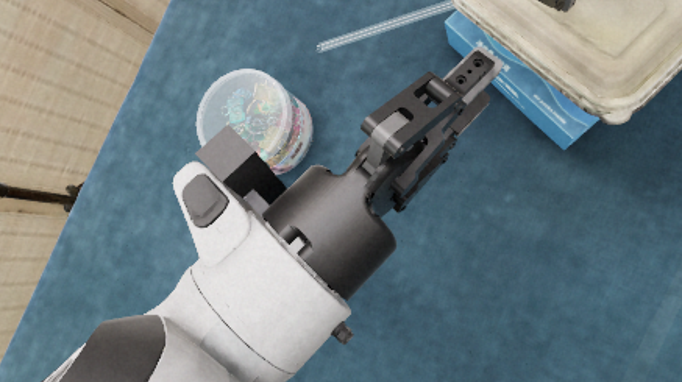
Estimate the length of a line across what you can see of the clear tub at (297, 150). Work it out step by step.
Actual span ≈ 7.7 cm
Edge pixels: (282, 172), (302, 102)
Span in the image = √((302 − 282)² + (172 − 102)²) = 73 px
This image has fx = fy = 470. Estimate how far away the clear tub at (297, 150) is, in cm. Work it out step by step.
Depth = focal length × actual span / span in the image = 470 × 7.7 / 73 = 49.6 cm
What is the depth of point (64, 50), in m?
1.04
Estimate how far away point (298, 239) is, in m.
0.26
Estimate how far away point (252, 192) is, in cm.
29.3
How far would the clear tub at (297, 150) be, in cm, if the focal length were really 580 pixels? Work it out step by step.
Depth = focal length × actual span / span in the image = 580 × 7.7 / 73 = 61.2 cm
